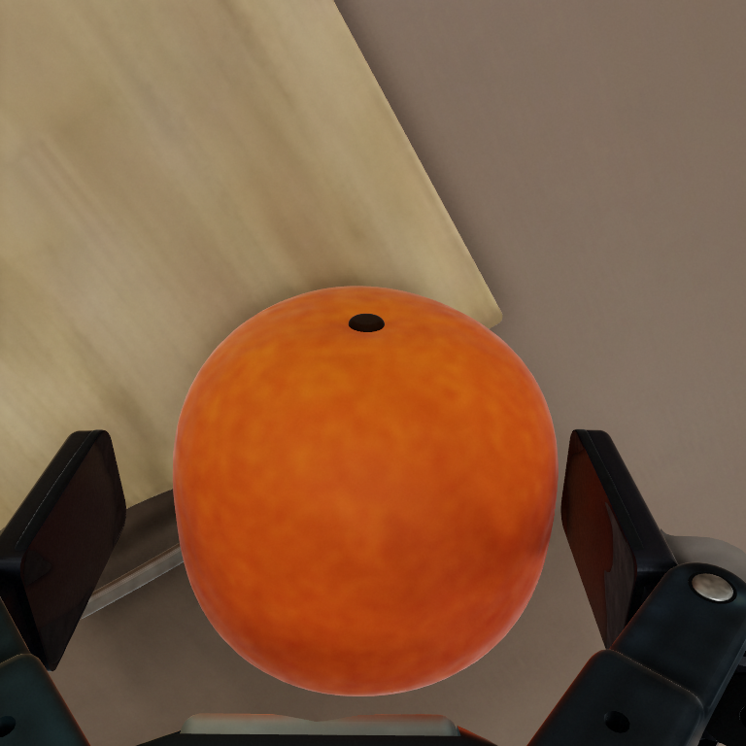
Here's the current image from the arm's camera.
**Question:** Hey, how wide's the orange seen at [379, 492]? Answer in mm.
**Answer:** 64 millimetres, roughly.

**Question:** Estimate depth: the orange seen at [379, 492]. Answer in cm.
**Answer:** Maybe 10.6 centimetres.

